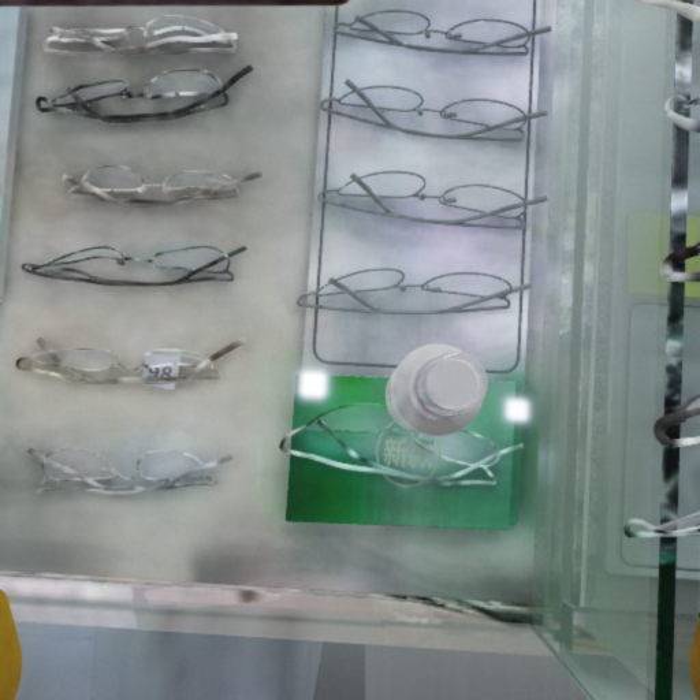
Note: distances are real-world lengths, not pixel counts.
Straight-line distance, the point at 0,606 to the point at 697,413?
About 26.7 centimeters
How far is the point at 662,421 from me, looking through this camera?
About 30.5 centimeters
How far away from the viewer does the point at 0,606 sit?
About 9.2 centimeters
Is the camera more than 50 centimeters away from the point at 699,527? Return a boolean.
False
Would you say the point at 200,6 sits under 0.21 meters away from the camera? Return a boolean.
False
